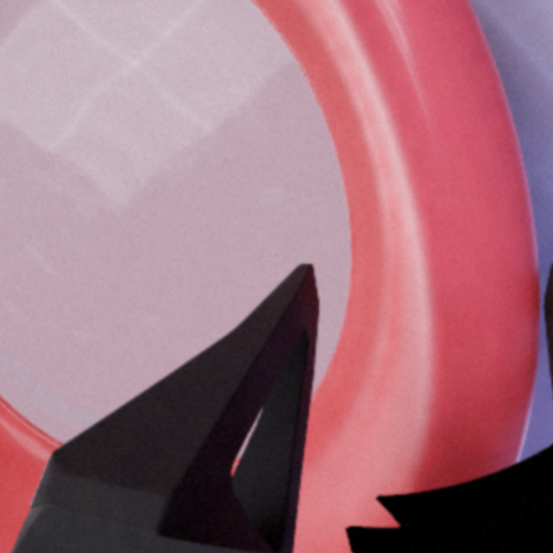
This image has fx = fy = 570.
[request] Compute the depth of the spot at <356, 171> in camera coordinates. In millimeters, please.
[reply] 196 millimetres
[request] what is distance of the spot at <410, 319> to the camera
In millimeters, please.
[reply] 146 millimetres
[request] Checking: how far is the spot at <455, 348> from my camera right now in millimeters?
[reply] 112 millimetres
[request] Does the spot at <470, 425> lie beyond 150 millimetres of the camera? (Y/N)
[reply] N
